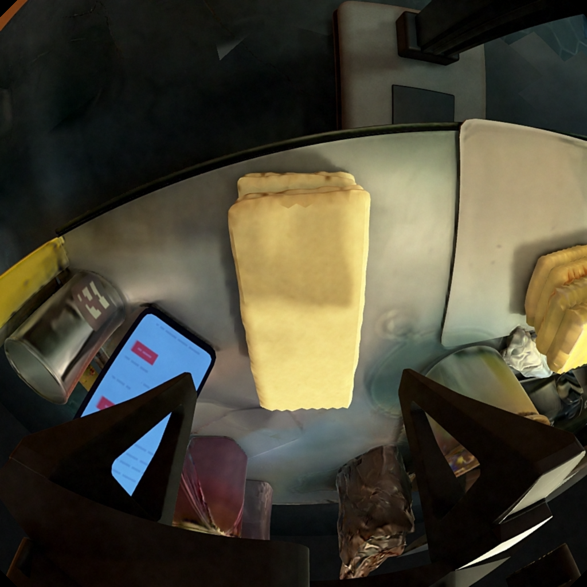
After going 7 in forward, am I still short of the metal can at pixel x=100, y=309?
no

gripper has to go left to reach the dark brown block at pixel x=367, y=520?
no

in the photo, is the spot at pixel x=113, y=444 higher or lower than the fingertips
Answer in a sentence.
The spot at pixel x=113, y=444 is lower in the photo.

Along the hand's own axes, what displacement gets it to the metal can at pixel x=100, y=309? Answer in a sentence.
Shift 6.8 in to the left, 0.5 in down and 3.5 in forward.

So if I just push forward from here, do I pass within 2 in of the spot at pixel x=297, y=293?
yes

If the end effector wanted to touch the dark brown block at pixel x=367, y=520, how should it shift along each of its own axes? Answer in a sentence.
The fingertips will meet the dark brown block at pixel x=367, y=520 after a gripper-frame move of 4.1 in to the right, 13.3 in down and 2.4 in forward.

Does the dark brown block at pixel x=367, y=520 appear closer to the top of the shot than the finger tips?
No.

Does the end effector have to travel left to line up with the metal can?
yes

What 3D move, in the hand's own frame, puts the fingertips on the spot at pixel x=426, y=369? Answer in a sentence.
The fingertips will meet the spot at pixel x=426, y=369 after a gripper-frame move of 5.3 in to the right, 3.7 in down and 4.8 in forward.

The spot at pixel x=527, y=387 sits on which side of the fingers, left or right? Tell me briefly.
Easy: right.

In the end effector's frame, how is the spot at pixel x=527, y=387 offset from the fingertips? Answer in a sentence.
Using the gripper's own axes, the move from the fingertips to the spot at pixel x=527, y=387 is 10.9 in to the right, 4.6 in down and 3.6 in forward.

